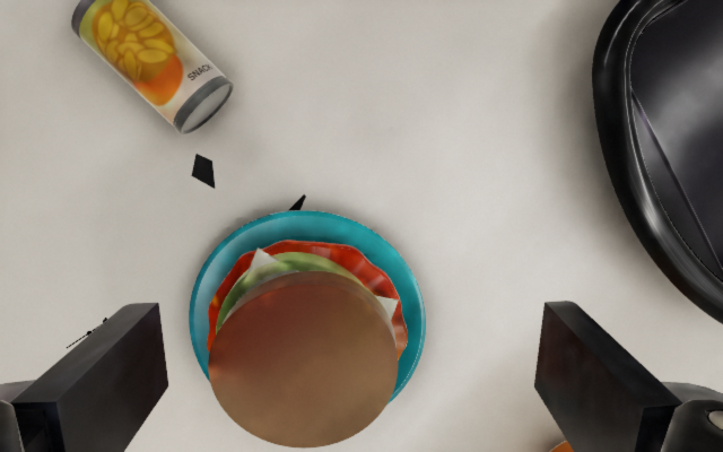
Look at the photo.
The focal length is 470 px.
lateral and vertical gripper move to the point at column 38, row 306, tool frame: left 13.7 cm; down 3.3 cm
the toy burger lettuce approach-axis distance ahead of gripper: 5.7 cm
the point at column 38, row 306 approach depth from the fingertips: 7.9 cm
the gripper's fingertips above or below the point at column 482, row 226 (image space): below
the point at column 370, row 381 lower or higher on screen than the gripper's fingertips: lower
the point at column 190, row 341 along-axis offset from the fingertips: 8.1 cm
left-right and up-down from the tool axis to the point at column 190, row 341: left 7.4 cm; down 5.1 cm
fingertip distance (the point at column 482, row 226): 11.1 cm
